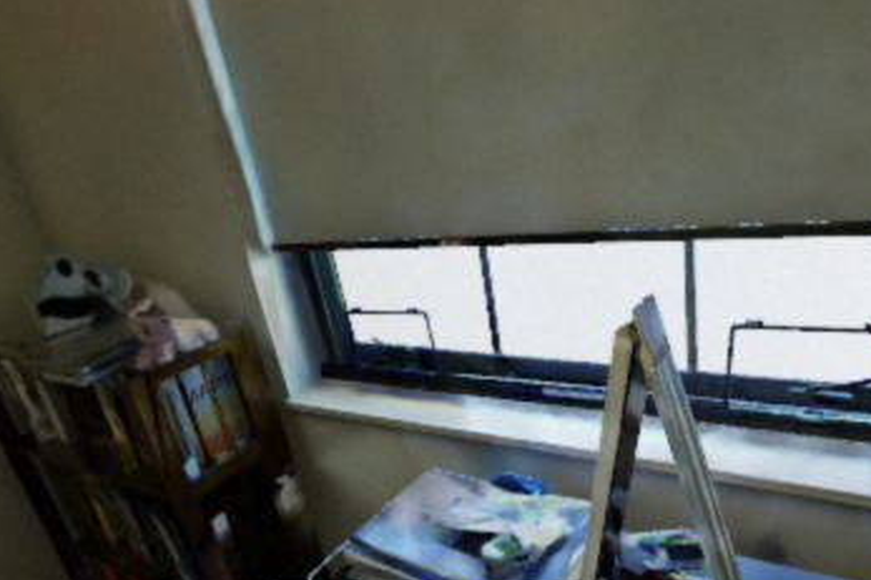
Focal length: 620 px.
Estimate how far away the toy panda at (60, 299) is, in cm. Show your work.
Real size ~ 16.3 cm
Edge pixels: (46, 253), (70, 328)
Size in pixels = sqrt((70 - 46)**2 + (328 - 253)**2) = 79 px
Distance from the camera = focal length * real size / size in pixels = 620 * 16.3 / 79 = 127.9 cm
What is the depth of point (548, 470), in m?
1.061
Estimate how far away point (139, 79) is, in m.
1.223
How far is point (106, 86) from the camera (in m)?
1.289
